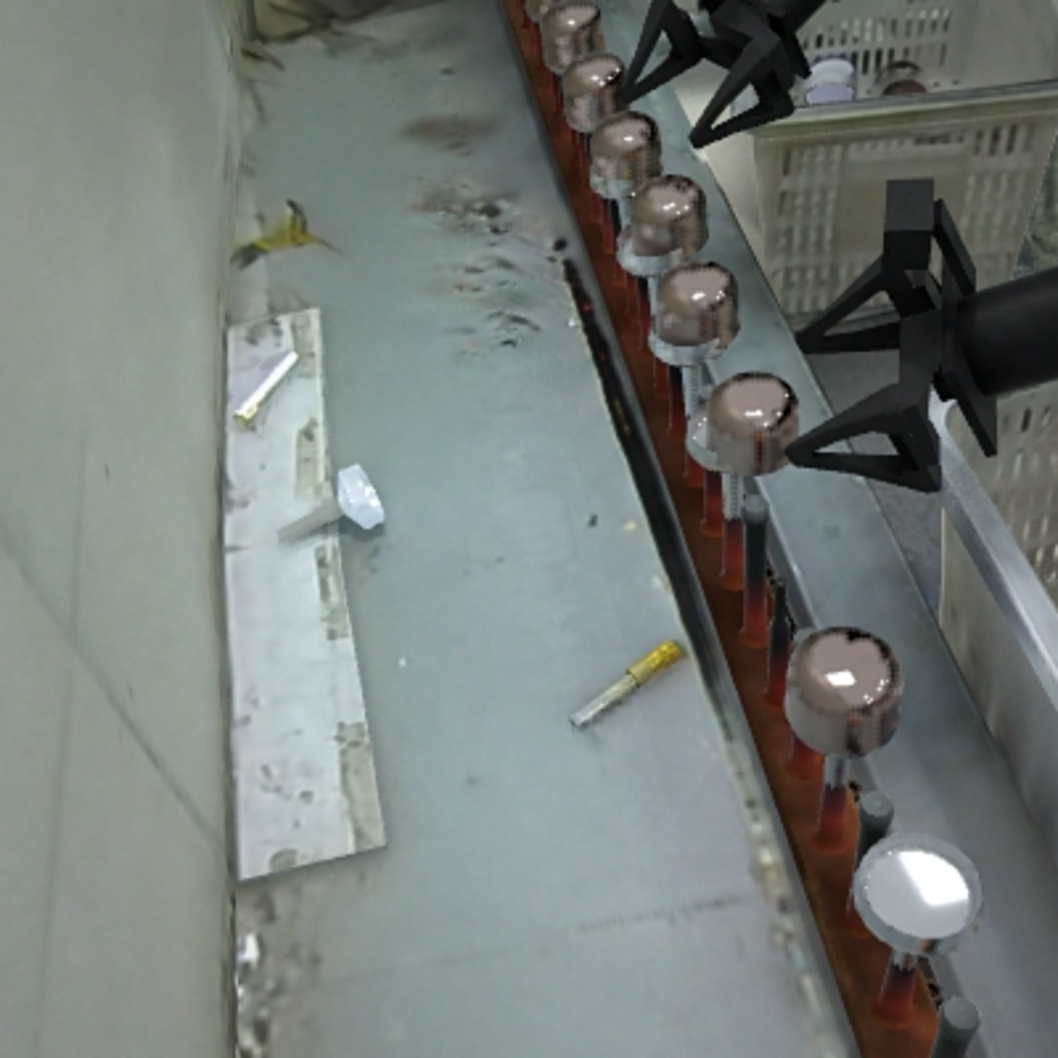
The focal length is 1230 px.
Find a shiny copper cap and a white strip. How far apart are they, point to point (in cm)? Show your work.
Shiny copper cap: pixel (638, 144), depth ≈ 92.5 cm
White strip: pixel (289, 810), depth ≈ 85.4 cm
Offset across the image ≈ 54.9 cm
Depth offset = 92.5 - 85.4 = 7.1 cm
Straight-line distance = √(offset across the image² + depth offset²) = √(54.9² + 7.1²) = 55.4 cm
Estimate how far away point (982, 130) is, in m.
1.119
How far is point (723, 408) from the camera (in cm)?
72.1
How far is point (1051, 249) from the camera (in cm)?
209.9
